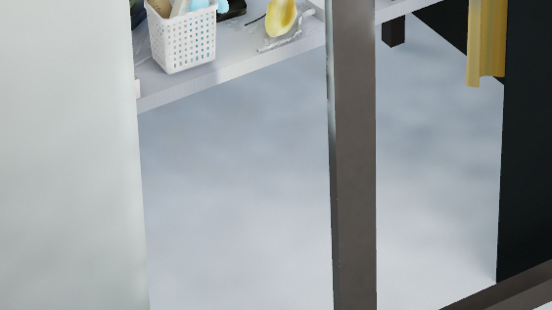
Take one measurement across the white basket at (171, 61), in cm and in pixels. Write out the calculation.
Physical size ≈ 11.6 cm
Opposite edges: (149, 36), (215, 31)
Apparent size = sqrt((215 - 149)^2 + (36 - 31)^2) = 66 px
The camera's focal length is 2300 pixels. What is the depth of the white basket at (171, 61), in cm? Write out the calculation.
Distance = focal length * physical size / apparent size = 2300 * 11.6 / 66 = 404.2 cm
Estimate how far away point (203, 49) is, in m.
4.056
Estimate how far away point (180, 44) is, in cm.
404.9
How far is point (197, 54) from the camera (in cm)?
404.5
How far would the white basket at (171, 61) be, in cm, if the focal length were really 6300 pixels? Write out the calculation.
Distance = focal length * physical size / apparent size = 6300 * 11.6 / 66 = 1107.3 cm
